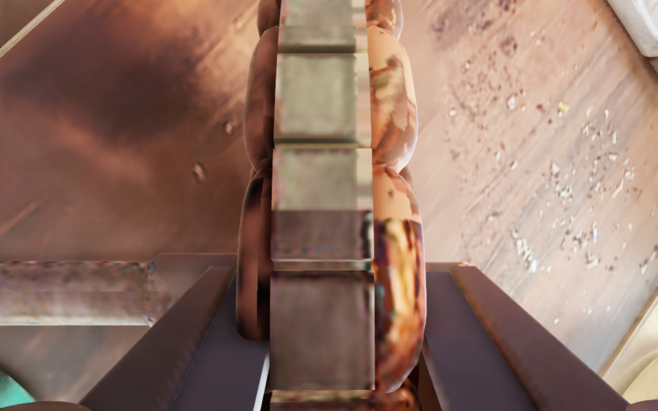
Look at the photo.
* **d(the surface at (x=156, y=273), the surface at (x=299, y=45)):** 65 mm
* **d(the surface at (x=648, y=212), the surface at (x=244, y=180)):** 210 mm
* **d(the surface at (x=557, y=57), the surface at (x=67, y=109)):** 186 mm
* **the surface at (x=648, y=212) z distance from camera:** 320 mm
